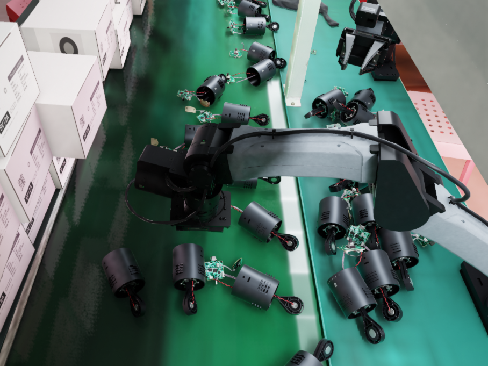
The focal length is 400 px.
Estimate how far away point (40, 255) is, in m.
0.73
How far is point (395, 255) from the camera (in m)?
0.70
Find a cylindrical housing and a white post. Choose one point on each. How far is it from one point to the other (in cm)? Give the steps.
Cylindrical housing: at (265, 289), depth ≈ 64.5 cm
White post: at (308, 19), depth ≈ 91.4 cm
Gap across the image ≈ 55.9 cm
Depth gap = 91.4 - 64.5 = 26.9 cm
Straight-line distance = √(gap across the image² + depth gap²) = √(55.9² + 26.9²) = 62.0 cm
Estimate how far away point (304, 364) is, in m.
0.57
